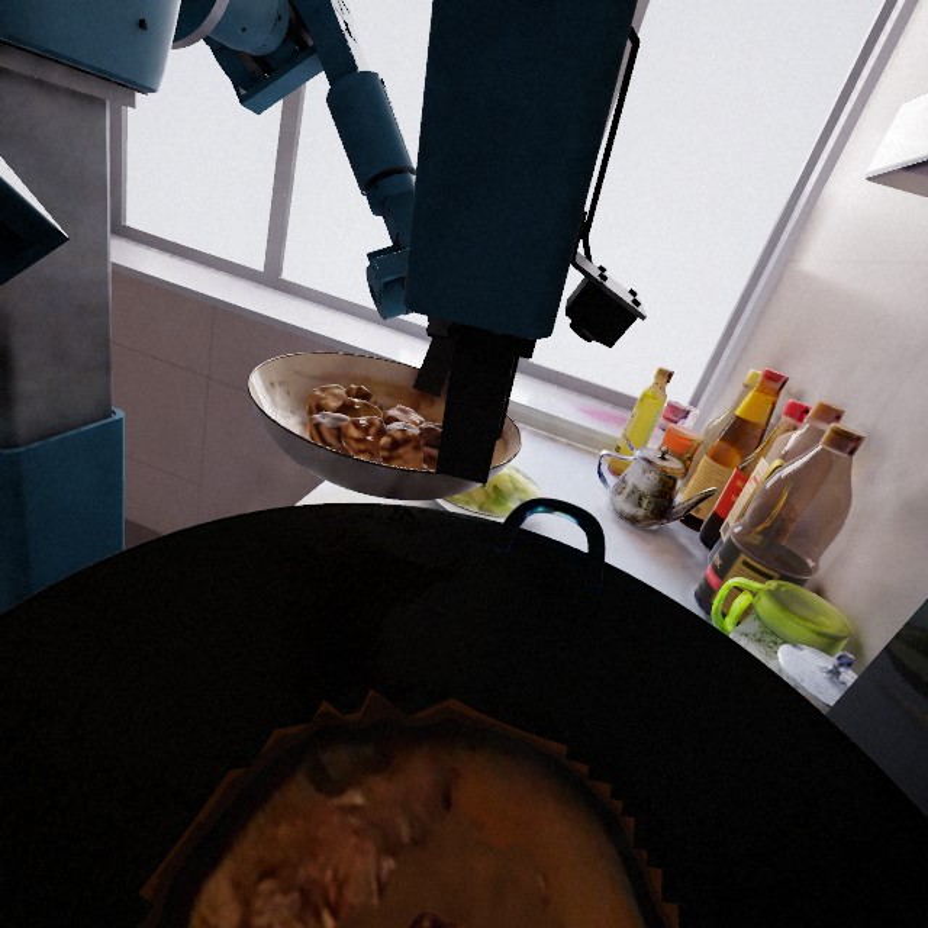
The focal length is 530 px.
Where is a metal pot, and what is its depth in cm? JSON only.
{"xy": [643, 498], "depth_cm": 79.8}
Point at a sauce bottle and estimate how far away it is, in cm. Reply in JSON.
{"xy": [780, 528], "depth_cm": 57.8}
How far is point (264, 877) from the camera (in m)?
0.219
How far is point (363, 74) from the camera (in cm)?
66.7
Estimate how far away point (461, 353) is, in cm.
20.3
